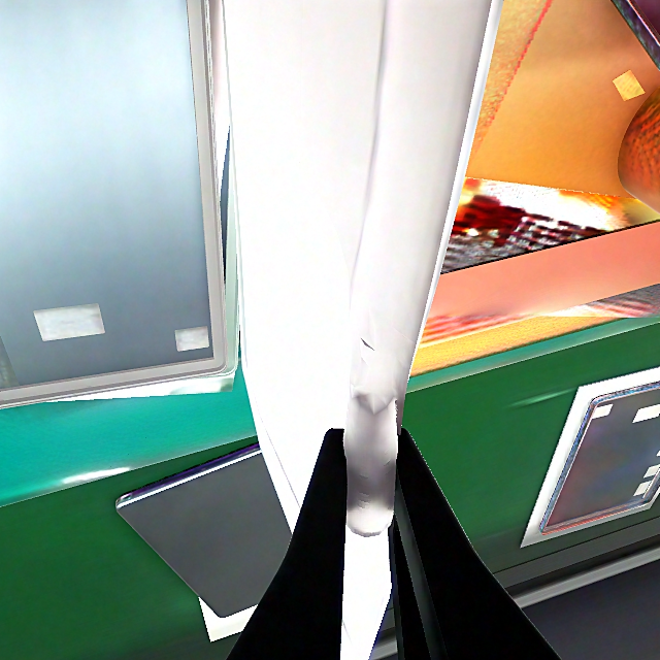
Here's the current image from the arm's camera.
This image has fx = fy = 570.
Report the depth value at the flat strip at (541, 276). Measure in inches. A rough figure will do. 16 in
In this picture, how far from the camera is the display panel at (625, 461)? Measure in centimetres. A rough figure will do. 69 cm
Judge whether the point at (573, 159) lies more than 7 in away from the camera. Yes
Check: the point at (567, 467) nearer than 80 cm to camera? Yes
